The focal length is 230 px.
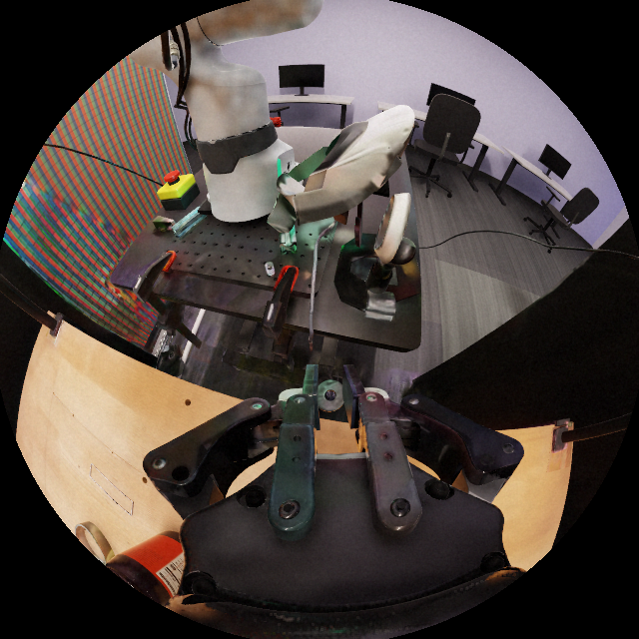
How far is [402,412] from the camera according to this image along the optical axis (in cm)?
8.6

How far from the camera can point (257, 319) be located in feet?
1.001

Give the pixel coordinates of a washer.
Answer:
(325, 385)

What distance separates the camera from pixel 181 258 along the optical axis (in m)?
0.329

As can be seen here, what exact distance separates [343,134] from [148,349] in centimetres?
149.6

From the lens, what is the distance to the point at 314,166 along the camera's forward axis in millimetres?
283

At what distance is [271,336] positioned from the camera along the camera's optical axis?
0.262 meters

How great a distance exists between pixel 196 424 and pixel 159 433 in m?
0.058

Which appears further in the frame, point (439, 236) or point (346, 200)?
point (439, 236)

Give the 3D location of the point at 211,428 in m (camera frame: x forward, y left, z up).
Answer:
(0.070, 0.040, -0.040)

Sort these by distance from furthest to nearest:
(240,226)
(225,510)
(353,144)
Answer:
(240,226), (353,144), (225,510)

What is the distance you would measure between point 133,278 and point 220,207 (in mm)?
226

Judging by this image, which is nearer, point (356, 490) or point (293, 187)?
point (356, 490)

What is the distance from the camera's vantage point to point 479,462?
0.048 m

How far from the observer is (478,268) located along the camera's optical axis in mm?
1486

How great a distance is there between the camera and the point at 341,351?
1.157m

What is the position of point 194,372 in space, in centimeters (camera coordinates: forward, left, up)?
(107.4, 68.3, -29.1)
